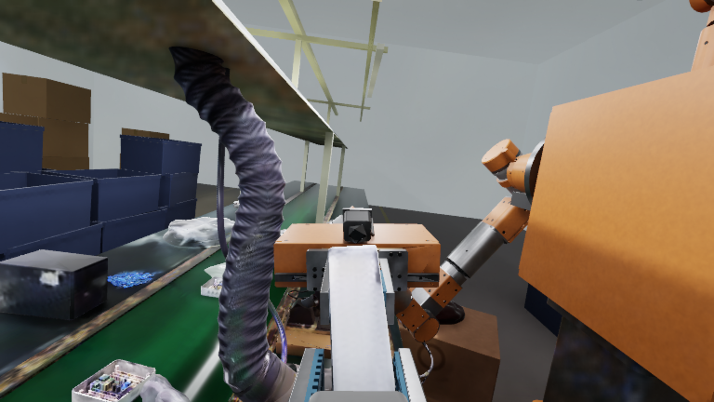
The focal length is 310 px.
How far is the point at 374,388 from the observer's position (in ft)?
0.438

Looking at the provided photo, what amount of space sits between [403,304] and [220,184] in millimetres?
380

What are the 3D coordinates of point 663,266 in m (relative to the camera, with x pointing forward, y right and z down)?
(0.269, 0.263, 0.056)

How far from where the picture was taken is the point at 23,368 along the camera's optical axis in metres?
0.610

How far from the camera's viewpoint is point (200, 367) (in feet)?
2.235

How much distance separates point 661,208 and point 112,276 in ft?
4.307

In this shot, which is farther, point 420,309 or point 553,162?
point 420,309

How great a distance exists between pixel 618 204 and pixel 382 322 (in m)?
0.314

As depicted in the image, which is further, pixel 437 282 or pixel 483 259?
pixel 483 259

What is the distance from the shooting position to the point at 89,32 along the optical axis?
1.316 feet

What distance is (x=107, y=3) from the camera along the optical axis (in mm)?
298

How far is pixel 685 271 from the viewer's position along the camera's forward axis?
25.1cm

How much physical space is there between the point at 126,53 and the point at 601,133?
671 mm

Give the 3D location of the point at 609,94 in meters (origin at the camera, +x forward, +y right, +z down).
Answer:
(0.352, 0.284, -0.120)

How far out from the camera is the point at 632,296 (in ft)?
0.964

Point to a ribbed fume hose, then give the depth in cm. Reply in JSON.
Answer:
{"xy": [252, 295], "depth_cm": 44.4}

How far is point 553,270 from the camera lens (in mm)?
408

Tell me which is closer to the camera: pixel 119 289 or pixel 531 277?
pixel 531 277
